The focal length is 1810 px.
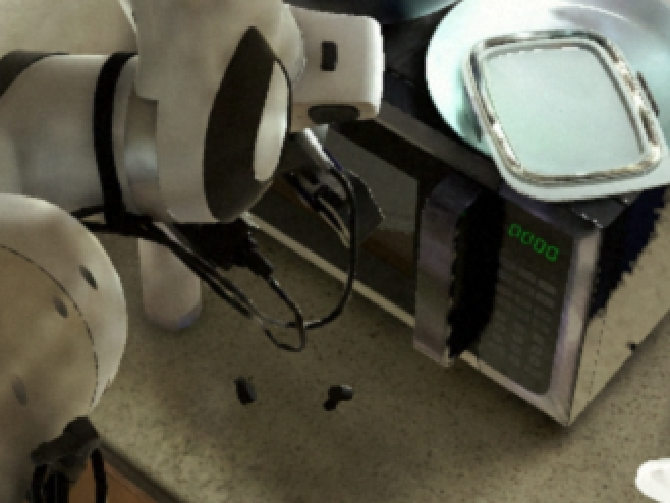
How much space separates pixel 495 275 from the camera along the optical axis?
1.458m

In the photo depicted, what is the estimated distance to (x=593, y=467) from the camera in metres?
1.539

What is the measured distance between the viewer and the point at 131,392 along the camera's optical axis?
1.583 metres

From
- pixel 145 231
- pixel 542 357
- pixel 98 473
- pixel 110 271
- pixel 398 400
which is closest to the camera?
pixel 98 473

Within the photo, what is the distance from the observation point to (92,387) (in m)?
0.799

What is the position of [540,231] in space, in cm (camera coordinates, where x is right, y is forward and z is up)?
(15.7, 138.3, 1.6)

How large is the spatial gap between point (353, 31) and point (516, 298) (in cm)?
40.0

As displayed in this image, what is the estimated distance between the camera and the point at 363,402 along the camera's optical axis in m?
1.579

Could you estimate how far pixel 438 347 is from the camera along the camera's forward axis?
1.506m

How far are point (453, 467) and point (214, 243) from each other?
0.492m

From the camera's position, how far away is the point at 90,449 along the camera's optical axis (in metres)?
0.739

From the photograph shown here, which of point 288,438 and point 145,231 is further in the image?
point 288,438

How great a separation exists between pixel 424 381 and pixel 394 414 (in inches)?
1.76

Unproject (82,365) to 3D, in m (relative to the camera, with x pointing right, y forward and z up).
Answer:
(-0.110, 0.784, -0.050)

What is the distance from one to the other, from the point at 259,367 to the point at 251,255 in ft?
1.629

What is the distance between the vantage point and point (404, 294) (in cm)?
156.5

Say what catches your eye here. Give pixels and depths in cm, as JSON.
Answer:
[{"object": "lunch box lid", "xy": [595, 131], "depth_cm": 137.7}]

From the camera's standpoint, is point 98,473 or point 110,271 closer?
point 98,473
